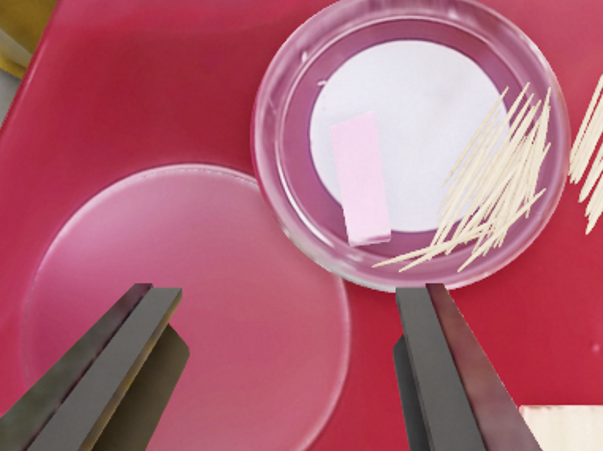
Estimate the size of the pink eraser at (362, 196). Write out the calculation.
True size ≈ 5.9 cm
Edges: (351, 118), (369, 243)
Apparent size = √((369 - 351)² + (243 - 118)²) = 126 px
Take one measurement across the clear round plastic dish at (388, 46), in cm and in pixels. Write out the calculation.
True size ≈ 14.9 cm
Edges: (250, 140), (570, 140)
Apparent size = 570 - 250 = 320 px
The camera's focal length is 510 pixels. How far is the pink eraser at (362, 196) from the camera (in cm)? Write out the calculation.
Depth = focal length · true size / apparent size = 510 · 5.9 / 126 = 23.9 cm
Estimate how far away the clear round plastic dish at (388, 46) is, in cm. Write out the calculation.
Depth = focal length · true size / apparent size = 510 · 14.9 / 320 = 23.7 cm
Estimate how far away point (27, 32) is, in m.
0.582
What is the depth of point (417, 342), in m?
0.104
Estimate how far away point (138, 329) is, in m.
0.108
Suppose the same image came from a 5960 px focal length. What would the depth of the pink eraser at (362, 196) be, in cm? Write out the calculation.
Depth = focal length · true size / apparent size = 5960 · 5.9 / 126 = 279.1 cm
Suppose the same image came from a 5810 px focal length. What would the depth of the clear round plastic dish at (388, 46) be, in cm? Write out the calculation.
Depth = focal length · true size / apparent size = 5810 · 14.9 / 320 = 270.5 cm
